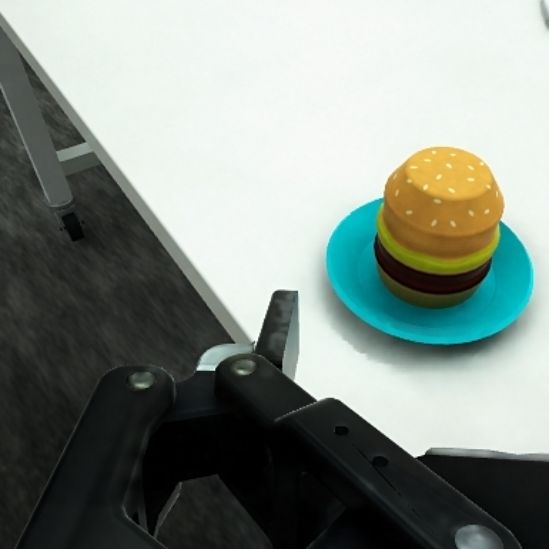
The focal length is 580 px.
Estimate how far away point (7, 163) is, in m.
1.62
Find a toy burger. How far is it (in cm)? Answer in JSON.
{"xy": [458, 200], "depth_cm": 22.1}
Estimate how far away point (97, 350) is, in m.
1.21
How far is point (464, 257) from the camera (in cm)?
23.5
